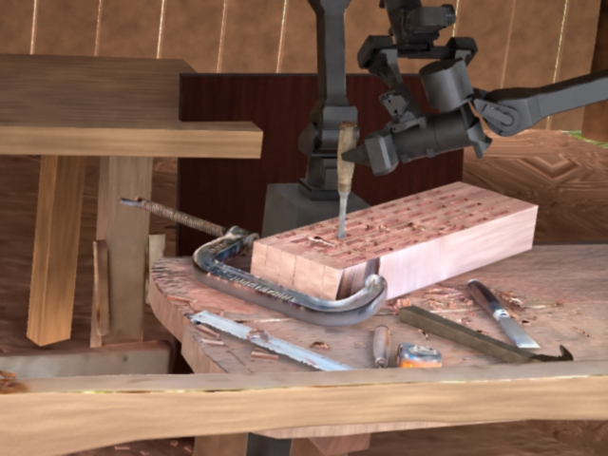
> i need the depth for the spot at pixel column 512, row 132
About 10.1 feet.
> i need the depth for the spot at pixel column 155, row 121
About 13.7 feet.
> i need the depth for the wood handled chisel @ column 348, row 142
About 10.4 feet.
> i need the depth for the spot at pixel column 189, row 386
About 8.2 feet.
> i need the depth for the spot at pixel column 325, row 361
About 9.5 feet.
